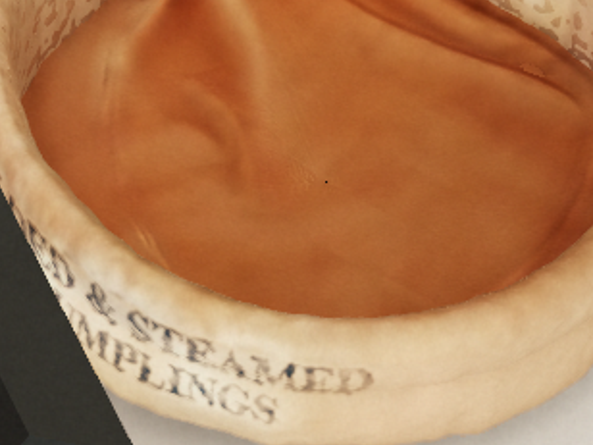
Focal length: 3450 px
Measure the straight-line distance from the spot at column 409, row 76 to the spot at column 10, row 349. In millimeters, please. Return JSON.
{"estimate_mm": 571}
nearer the camera? the spot at column 10, row 349 or the spot at column 409, row 76
Return JSON.
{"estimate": "spot at column 10, row 349"}
How far into the scene is the spot at column 324, row 222, counting from the camera? In millimeters, please. Return JSON.
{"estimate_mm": 1101}
How far off is the spot at column 101, row 157 from whoever took this picture? In millimeters, please. Return JSON.
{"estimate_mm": 1109}
Need depth of the spot at column 507, row 180 from the camera. In millimeters, please. Return JSON.
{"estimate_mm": 1114}
I'd like the distance from the camera to the spot at column 156, row 255. In millimeters, please. Return JSON.
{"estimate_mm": 1089}
depth from camera for the spot at column 135, row 110
In millimeters, please. Return JSON.
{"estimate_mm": 1121}
